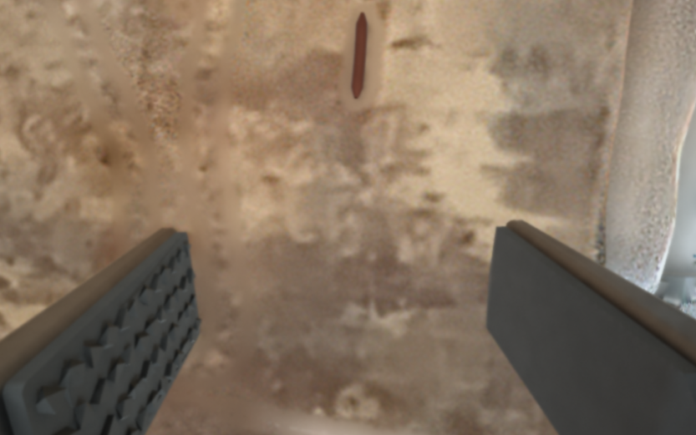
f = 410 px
Q1. What's the as-the-crow-flies distance from the thin reddish-brown stick at (363, 38) to pixel (350, 147)?
(A) 2.3 cm
(B) 4.1 cm
A1. B

Q2. What's the depth of the thin reddish-brown stick at (363, 38) in this frame?
(A) 15.8 cm
(B) 40.1 cm
(C) 25.2 cm
A2. A

Q3. Looking at this photo, what's the depth of pixel (19, 318)?
(A) 162.5 cm
(B) 16.5 cm
(C) 35.4 cm
(D) 75.9 cm
A3. B

Q4. Quick one: depth of pixel (350, 147)?
(A) 9.2 cm
(B) 28.0 cm
(C) 16.1 cm
A4. C

